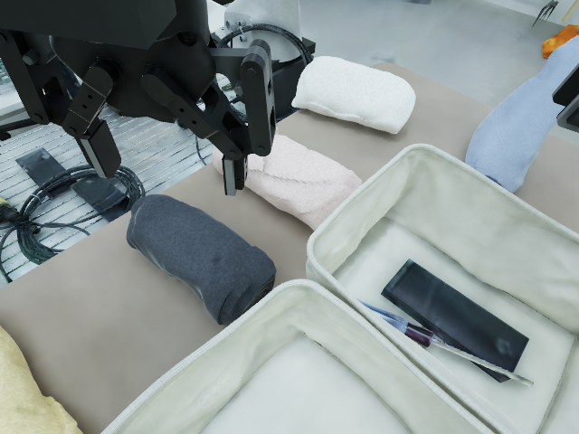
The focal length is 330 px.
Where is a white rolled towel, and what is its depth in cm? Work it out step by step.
Location: (319, 81)
Opposite edges: (299, 77), (413, 108)
Span in pixels = √((413 - 299)² + (108 - 77)²) = 118 px
Physical span ≈ 21.1 cm
Depth = focal length × physical span / span in pixels = 330 × 21.1 / 118 = 59.0 cm
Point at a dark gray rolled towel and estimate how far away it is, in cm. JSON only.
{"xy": [224, 284], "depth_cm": 34.3}
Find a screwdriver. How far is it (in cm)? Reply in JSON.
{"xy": [394, 319], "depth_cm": 36.6}
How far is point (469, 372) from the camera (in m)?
0.359
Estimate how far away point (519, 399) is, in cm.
34.4
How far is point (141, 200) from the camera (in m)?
0.421
